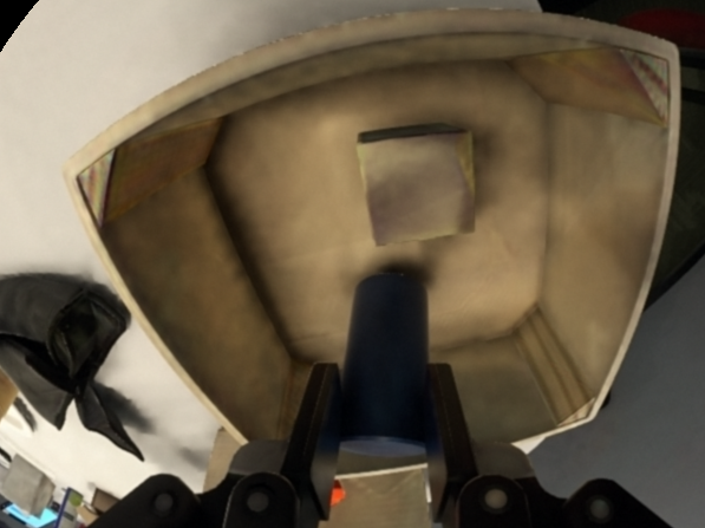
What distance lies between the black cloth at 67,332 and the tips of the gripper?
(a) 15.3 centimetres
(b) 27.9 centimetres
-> a
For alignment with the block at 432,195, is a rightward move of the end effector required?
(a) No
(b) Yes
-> b
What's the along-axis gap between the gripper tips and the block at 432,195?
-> 1.4 centimetres
